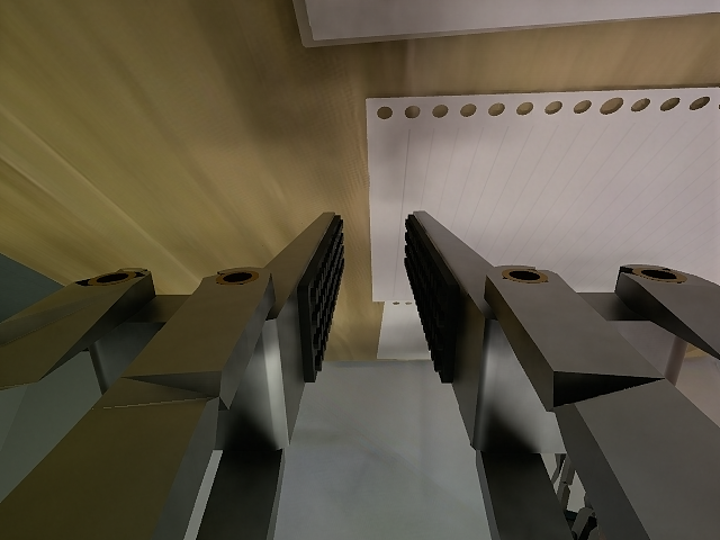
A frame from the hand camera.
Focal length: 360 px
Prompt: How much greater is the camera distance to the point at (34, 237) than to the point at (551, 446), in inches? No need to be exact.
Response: about 6 inches

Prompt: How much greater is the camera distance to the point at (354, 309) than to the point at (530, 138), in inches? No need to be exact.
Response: about 6 inches

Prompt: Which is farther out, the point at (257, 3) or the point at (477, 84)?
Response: the point at (477, 84)

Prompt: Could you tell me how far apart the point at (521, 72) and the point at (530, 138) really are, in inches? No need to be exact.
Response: about 1 inch

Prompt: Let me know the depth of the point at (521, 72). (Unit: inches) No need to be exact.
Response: about 4 inches

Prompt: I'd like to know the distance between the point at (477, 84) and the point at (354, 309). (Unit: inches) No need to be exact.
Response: about 8 inches

